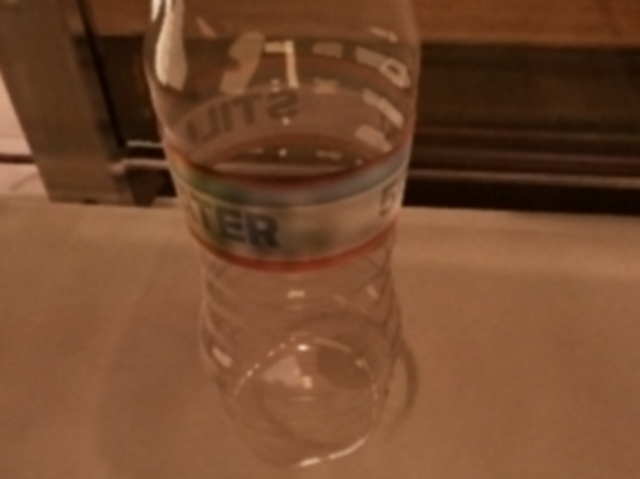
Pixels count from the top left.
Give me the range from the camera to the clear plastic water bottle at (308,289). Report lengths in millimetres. 145
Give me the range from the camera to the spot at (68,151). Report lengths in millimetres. 340
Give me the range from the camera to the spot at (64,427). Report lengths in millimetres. 220
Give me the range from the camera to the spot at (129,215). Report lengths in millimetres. 323
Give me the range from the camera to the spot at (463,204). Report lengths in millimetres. 836
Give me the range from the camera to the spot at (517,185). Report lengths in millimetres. 805
